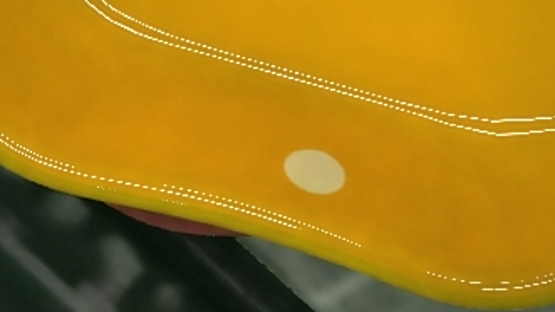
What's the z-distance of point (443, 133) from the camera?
16 centimeters
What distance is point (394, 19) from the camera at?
16 centimeters
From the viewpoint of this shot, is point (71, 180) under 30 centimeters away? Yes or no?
yes
